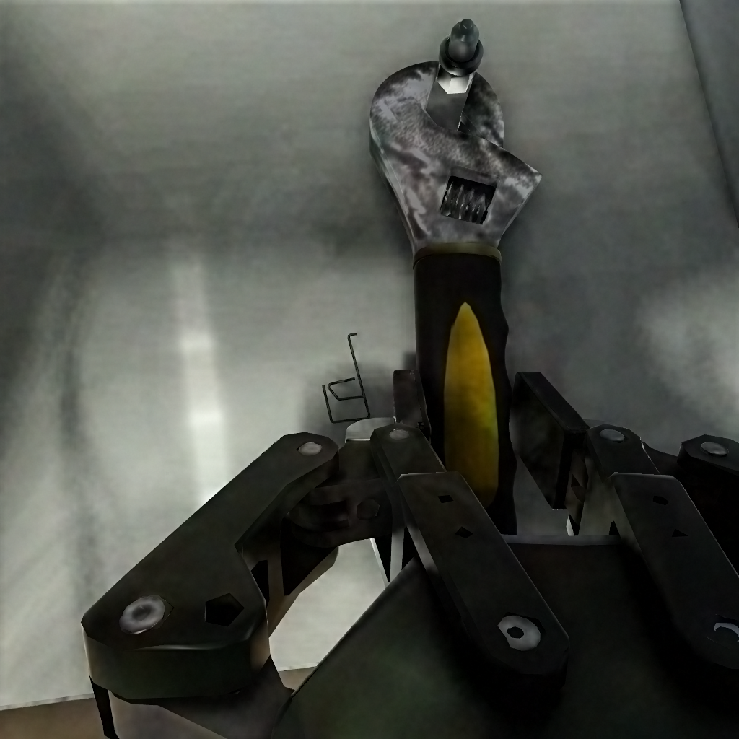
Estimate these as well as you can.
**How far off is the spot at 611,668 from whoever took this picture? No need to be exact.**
0.07 m.

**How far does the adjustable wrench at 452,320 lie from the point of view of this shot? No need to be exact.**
0.17 m.

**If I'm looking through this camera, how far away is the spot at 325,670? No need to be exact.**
0.07 m.

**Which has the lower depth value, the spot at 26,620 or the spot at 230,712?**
The spot at 230,712.

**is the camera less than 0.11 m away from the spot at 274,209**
Nope.

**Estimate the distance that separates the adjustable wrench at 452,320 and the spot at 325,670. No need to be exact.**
0.11 m.

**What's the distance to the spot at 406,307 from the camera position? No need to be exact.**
0.19 m.

